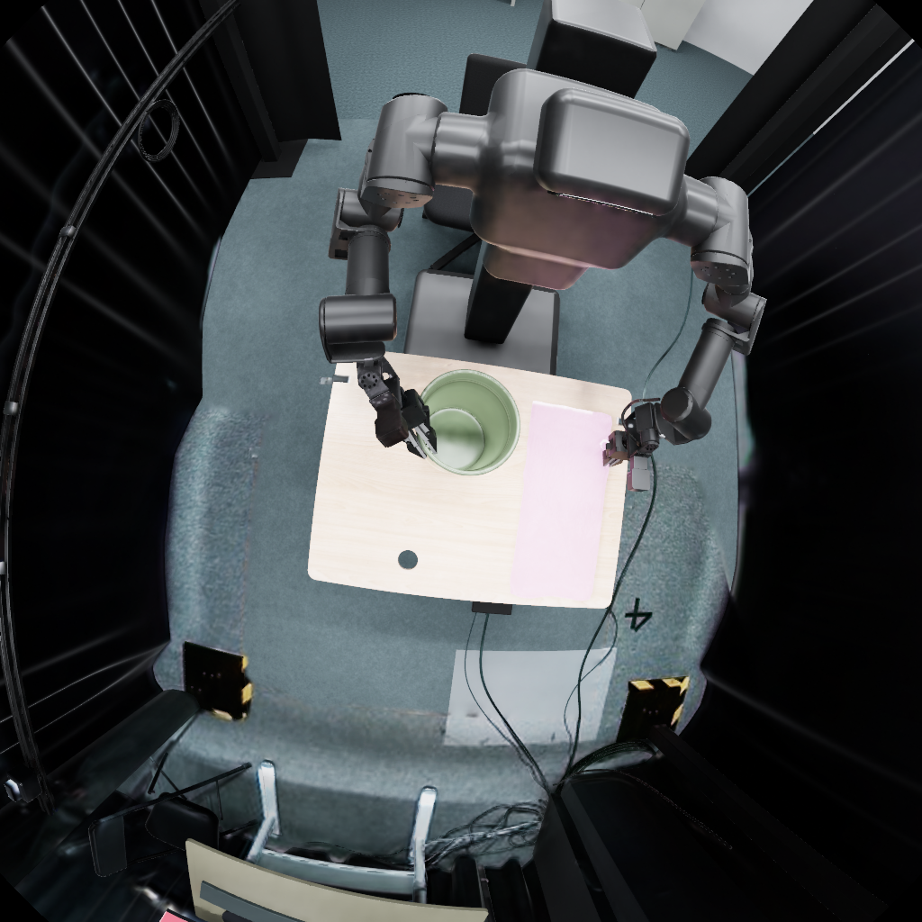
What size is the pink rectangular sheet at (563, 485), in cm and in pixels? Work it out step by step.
Actual size: about 49.2 cm
Edge pixels: (550, 596), (573, 407)
Apparent size = sqrt((573 - 550)^2 + (596 - 407)^2) = 190 px
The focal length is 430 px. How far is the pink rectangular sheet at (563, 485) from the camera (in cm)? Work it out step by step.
Depth = focal length * actual size / apparent size = 430 * 49.2 / 190 = 111.3 cm
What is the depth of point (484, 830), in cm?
153.8
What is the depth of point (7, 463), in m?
0.558
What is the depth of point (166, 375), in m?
1.309
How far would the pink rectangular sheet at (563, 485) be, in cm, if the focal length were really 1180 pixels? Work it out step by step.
Depth = focal length * actual size / apparent size = 1180 * 49.2 / 190 = 305.6 cm
